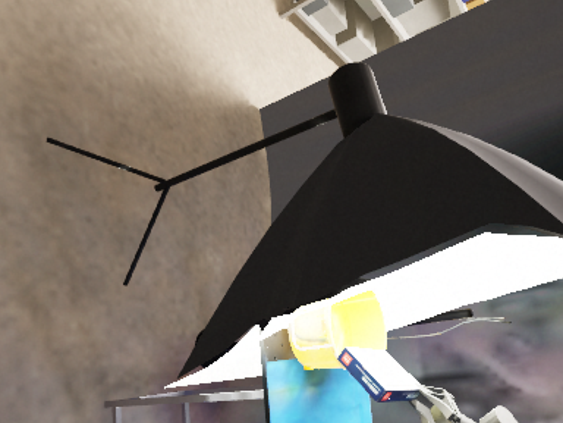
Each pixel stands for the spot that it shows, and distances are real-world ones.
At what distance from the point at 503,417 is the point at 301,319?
19.59 inches

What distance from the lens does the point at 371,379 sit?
0.905 meters

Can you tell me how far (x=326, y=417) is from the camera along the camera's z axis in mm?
1150

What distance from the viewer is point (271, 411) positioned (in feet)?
3.263

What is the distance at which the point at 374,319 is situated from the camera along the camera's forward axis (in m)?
1.265

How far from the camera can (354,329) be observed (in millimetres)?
1291

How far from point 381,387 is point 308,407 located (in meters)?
0.293

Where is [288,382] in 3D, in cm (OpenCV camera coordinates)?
(1.5, 42.1, 106.8)

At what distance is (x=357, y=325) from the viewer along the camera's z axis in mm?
1289

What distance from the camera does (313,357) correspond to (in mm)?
1069

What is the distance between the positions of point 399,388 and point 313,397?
0.945 feet

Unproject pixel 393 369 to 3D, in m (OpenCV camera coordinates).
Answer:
(0.255, 0.370, 1.004)

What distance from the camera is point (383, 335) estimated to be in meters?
1.239

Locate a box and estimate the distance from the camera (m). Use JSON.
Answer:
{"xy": [387, 388], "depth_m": 0.887}

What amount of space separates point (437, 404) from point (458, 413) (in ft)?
0.151
